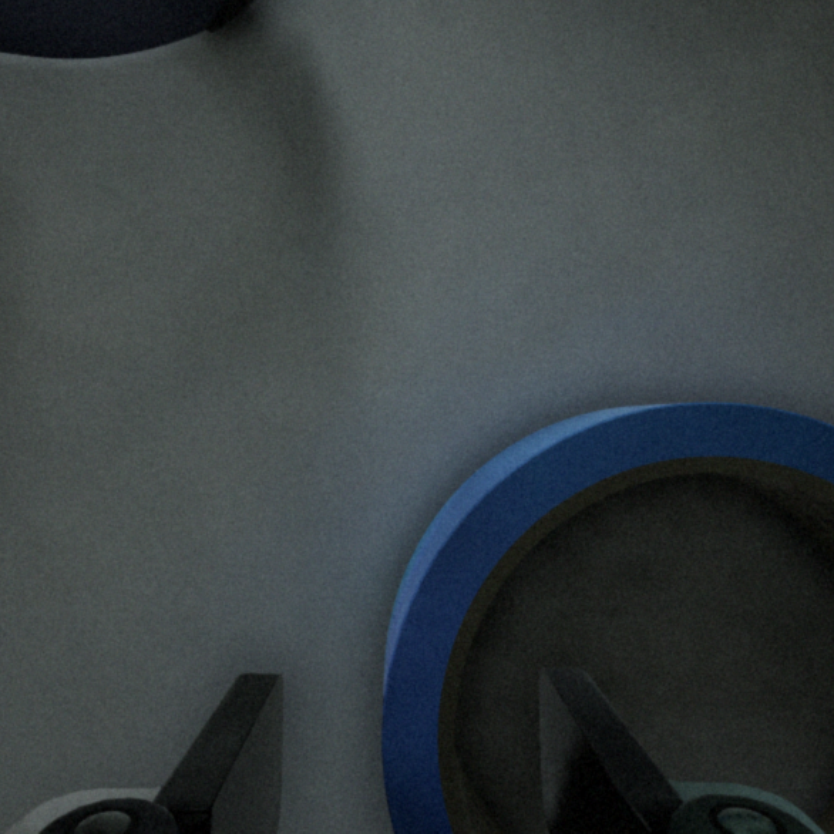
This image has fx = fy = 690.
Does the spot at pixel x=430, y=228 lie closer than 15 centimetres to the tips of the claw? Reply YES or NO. YES
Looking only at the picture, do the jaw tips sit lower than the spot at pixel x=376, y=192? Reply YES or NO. YES.
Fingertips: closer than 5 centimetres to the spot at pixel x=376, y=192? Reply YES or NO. NO
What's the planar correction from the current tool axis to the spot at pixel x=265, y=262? Move 2.7 centimetres to the left and 7.6 centimetres up.
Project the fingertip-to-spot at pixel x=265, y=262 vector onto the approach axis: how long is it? Around 2.2 centimetres forward.
